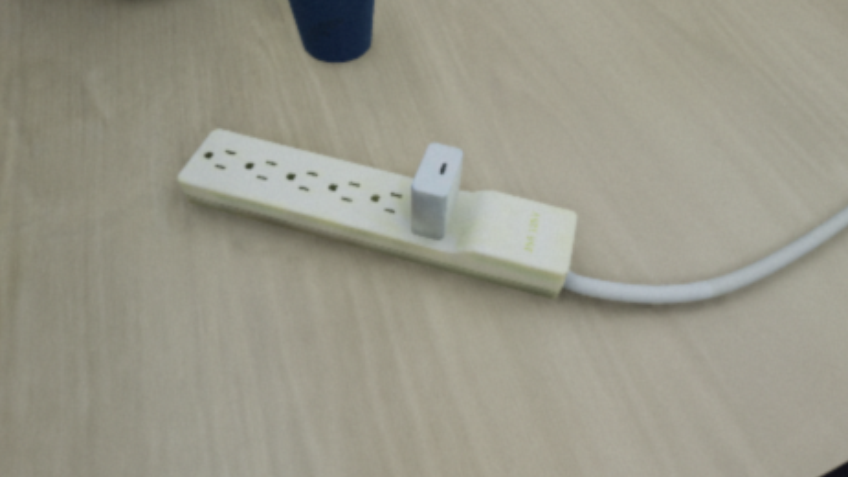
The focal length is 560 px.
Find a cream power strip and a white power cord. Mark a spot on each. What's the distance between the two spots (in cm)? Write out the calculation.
Cream power strip: at (527, 255), depth: about 34.0 cm
White power cord: at (738, 279), depth: about 37.1 cm
Difference across the image: about 14.3 cm
Depth difference = 37.1 - 34.0 = 3.1 cm
Straight-line distance = sqrt(difference across the image^2 + depth difference^2) = sqrt(14.3^2 + 3.1^2) = 14.6 cm
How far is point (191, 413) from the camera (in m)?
0.296
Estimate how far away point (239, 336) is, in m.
0.324
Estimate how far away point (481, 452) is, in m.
0.299
